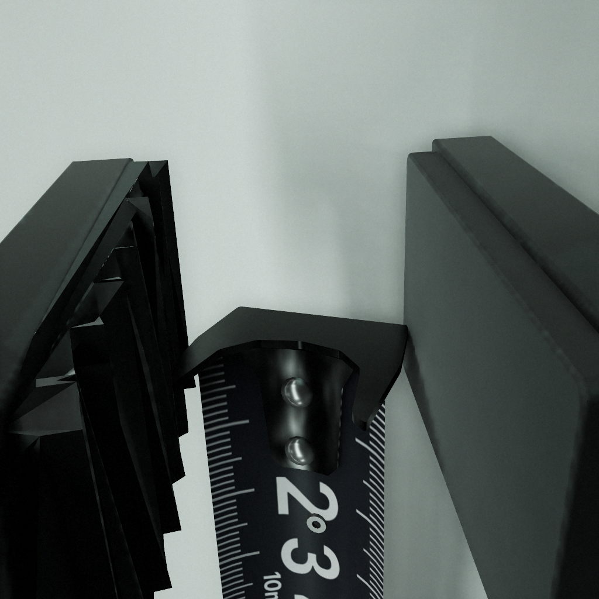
Q: Distance from point (x=220, y=75) to the black tape measure at (x=303, y=383)? Reply in plain English.
A: The estimated distance from point (x=220, y=75) to the black tape measure at (x=303, y=383) is 4.6 cm.
Q: Give the depth of point (x=80, y=3) relative to the camera. Reply in plain English.
A: The range from the camera to point (x=80, y=3) is 10.3 cm.
Q: Point (x=80, y=3) is how far from point (x=276, y=470)? Reply in plain English.
A: In the real scene, point (x=276, y=470) and point (x=80, y=3) are separated by 7.2 cm, point to point.
Q: Camera distance of the black tape measure at (x=303, y=383)? Reply in plain English.
A: The picture puts the black tape measure at (x=303, y=383) at a depth of 8.2 cm.
Q: Let me check the distance from point (x=331, y=288) to point (x=48, y=555). Reply in plain English.
A: Going straight from point (x=331, y=288) to point (x=48, y=555) covers 7.2 cm.
Q: Point (x=48, y=555) — depth? Reply in plain English.
A: Point (x=48, y=555) has a depth from the camera of 3.7 cm.
Q: From this vantage point, how far off is point (x=498, y=46)? Reply in plain English.
A: From the viewpoint of this photo, point (x=498, y=46) is 8.6 cm away.
